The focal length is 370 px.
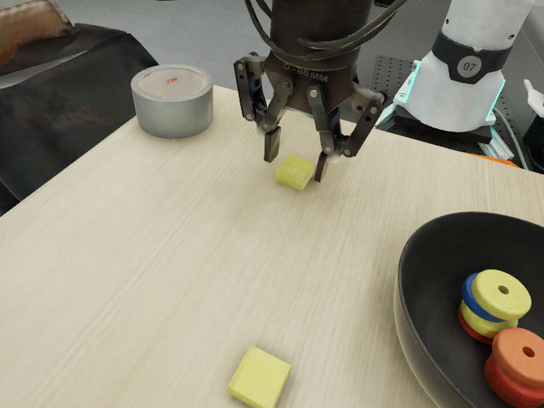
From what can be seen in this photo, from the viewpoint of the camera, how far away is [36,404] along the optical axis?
22.8 centimetres

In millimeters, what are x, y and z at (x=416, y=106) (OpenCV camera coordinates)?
(263, -177, 674)

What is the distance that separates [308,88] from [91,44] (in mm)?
642

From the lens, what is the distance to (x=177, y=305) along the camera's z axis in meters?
0.283

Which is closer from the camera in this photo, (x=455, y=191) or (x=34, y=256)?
(x=34, y=256)

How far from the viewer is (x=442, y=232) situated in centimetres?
29.2

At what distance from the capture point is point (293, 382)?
249 mm

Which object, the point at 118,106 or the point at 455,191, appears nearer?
the point at 455,191

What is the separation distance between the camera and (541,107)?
0.635 m

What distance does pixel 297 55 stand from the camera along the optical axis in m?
0.274

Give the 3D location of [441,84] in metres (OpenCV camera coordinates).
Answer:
(0.287, -0.201, 0.624)

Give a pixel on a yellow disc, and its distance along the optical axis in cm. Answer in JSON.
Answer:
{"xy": [508, 302], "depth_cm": 25.4}

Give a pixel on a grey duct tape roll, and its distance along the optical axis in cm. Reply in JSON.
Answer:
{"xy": [160, 92], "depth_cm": 47.3}

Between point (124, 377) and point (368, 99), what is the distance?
0.269 meters

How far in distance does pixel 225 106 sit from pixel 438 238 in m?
0.322

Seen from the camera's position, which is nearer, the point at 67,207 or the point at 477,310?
the point at 477,310

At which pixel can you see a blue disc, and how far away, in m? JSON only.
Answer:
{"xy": [483, 313], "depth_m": 0.263}

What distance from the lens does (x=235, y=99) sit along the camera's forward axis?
0.512 m

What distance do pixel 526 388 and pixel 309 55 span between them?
0.263 metres

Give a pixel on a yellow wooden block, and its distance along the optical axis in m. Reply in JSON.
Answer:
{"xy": [300, 170], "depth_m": 0.384}

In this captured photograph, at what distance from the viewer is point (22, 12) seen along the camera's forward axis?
29.32 inches

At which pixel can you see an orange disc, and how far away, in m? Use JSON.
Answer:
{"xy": [530, 361], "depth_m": 0.237}
